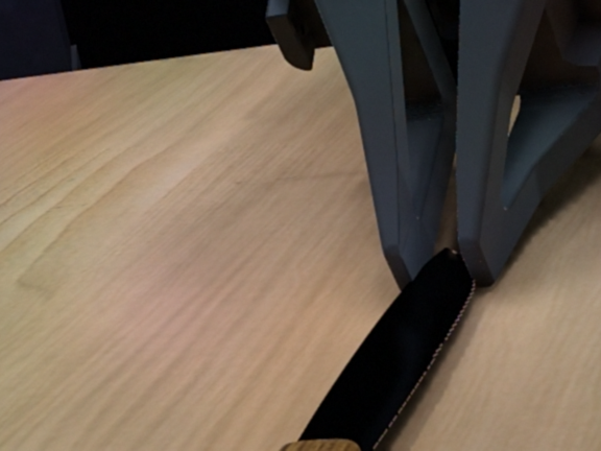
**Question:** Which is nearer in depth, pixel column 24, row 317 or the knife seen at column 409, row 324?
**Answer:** the knife seen at column 409, row 324

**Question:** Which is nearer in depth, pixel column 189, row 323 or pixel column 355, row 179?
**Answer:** pixel column 189, row 323

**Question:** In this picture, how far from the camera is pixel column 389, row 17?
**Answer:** 41.1 centimetres

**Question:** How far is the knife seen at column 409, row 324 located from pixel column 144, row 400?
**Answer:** 4.9 centimetres

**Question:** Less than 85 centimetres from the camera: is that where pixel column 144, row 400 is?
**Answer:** yes

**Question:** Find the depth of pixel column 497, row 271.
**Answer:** 39.9 centimetres

